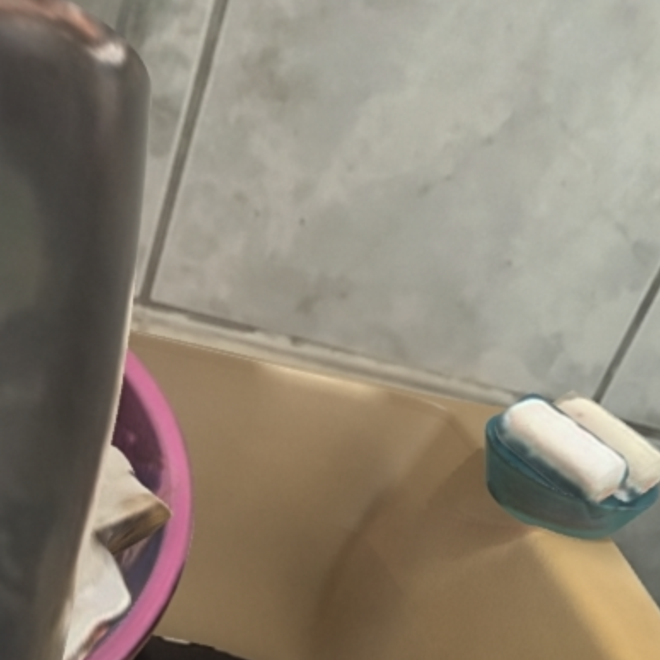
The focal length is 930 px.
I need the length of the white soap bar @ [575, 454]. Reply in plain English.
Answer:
Measured along its longest side, the white soap bar @ [575, 454] is about 2.8in.
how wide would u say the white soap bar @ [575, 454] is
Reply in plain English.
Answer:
To grasp the white soap bar @ [575, 454], the gripper must open about 1.3in.
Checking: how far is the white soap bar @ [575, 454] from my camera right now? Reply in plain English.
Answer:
The estimated depth of the white soap bar @ [575, 454] from the camera is 18.8in.
